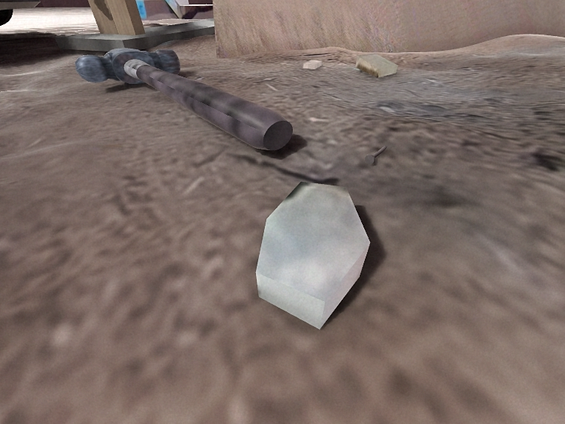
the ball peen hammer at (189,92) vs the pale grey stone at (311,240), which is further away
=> the ball peen hammer
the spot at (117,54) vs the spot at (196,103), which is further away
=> the spot at (117,54)
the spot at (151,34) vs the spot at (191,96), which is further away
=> the spot at (151,34)
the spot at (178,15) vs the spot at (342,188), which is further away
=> the spot at (178,15)
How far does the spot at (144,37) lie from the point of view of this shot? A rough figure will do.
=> 0.42 m
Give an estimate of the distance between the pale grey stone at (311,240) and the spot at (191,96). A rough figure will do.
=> 0.14 m
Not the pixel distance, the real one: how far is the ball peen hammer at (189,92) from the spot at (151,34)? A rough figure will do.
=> 0.43 m
